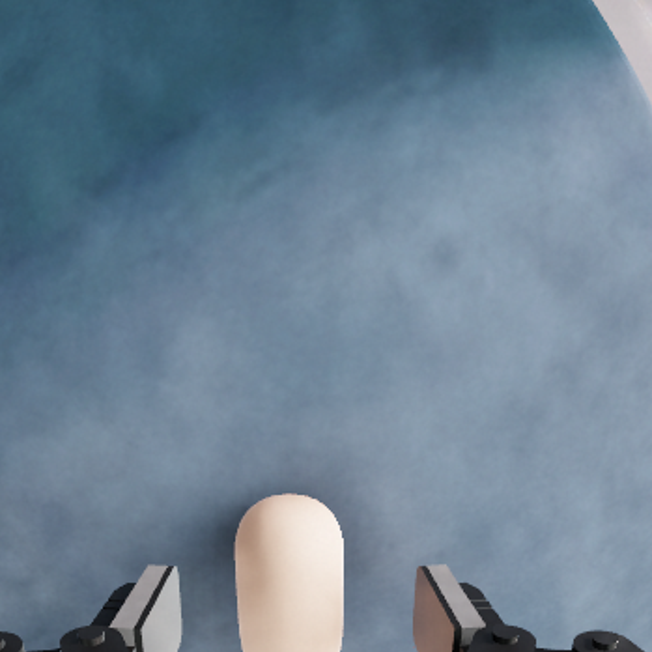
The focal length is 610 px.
Prompt: Measure how far the spot at pixel [283, 572] and the spot at pixel [475, 604] are from each other. Answer in inches. Leave out the unit.
Response: 1.8

Prompt: Tell me the distance from the viewpoint to the spot at pixel [333, 555]. Answer in inches. Leave out the unit.
Response: 5.5

Prompt: camera to the spot at pixel [253, 563] distance pls
Answer in inches. Leave out the unit.
Response: 5.3

Prompt: Compute the norm of the vector from the spot at pixel [333, 555] to the spot at pixel [281, 570]. Answer in inches. Leave out the unit.
Response: 0.5

Prompt: From the camera, how far is the spot at pixel [251, 639]? Answer in inches. Leave out the unit.
Response: 5.3

Prompt: Please tell me the depth of the spot at pixel [283, 572] as seen from the camera. Answer in inches. Leave out the unit.
Response: 5.2

Prompt: Can you tell if the spot at pixel [339, 641] is more than 9 inches away from the camera?
Response: No.

